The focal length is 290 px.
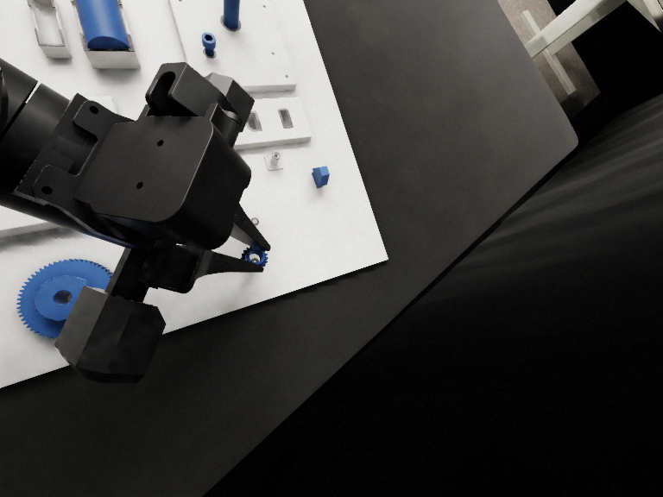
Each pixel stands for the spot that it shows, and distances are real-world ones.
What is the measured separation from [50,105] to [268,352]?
0.238m

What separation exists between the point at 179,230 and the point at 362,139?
1.011 feet

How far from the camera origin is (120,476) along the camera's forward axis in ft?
0.748

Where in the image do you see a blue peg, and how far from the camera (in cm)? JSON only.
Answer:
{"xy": [232, 9], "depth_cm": 29.3}

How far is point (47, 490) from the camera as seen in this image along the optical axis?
212mm

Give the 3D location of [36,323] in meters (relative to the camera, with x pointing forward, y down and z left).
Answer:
(0.214, 0.056, 0.221)

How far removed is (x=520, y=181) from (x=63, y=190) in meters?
0.550

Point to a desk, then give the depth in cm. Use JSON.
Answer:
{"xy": [568, 21], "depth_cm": 110.7}

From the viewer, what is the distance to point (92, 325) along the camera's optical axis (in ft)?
0.444

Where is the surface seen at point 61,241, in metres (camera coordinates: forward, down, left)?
(0.236, -0.006, 0.223)

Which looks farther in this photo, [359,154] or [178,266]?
[359,154]

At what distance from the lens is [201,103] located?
0.391ft

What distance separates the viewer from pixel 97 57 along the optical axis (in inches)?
10.17

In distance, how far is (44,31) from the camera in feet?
0.841

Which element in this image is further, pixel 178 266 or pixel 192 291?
pixel 192 291

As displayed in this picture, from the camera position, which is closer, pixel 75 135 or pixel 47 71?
pixel 75 135

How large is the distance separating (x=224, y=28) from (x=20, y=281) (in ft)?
1.009

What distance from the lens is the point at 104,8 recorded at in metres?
0.250

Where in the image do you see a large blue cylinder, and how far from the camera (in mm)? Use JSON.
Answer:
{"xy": [107, 25], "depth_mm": 248}

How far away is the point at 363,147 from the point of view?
0.368 m
